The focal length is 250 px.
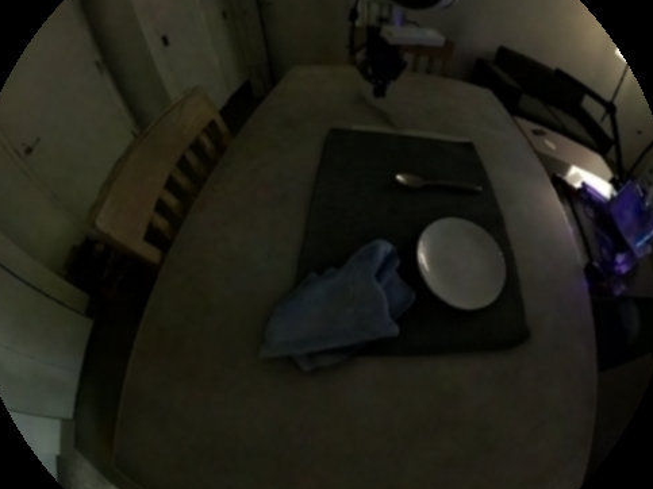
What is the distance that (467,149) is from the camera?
441 millimetres

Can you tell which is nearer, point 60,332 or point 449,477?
point 449,477

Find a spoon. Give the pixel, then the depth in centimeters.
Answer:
(413, 180), 39.2 centimeters

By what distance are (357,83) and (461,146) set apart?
1.267 ft

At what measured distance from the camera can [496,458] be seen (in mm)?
168

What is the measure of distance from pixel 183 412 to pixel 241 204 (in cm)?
33.2

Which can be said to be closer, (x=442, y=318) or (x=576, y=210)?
(x=442, y=318)

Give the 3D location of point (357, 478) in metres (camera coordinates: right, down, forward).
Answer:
(0.037, 0.262, 0.183)

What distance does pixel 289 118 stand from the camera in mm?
527

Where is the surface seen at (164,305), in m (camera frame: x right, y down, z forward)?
(-0.242, 0.092, 0.302)

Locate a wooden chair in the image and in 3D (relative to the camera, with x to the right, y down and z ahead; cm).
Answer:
[142,160], at (-32.9, -15.2, 33.5)

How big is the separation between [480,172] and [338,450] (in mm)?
512

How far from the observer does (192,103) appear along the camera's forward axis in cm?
43.8

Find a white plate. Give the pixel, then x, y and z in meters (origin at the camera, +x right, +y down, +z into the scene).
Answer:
(453, 264), at (0.176, 0.027, 0.308)

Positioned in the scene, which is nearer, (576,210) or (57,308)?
(576,210)

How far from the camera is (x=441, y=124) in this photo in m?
0.496

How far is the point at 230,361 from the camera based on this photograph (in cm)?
26.3

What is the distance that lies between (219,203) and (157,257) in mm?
148

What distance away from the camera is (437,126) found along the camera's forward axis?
49.2cm

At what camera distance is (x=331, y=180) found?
40.2cm

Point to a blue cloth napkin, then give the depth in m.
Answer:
(296, 327), 0.248 m
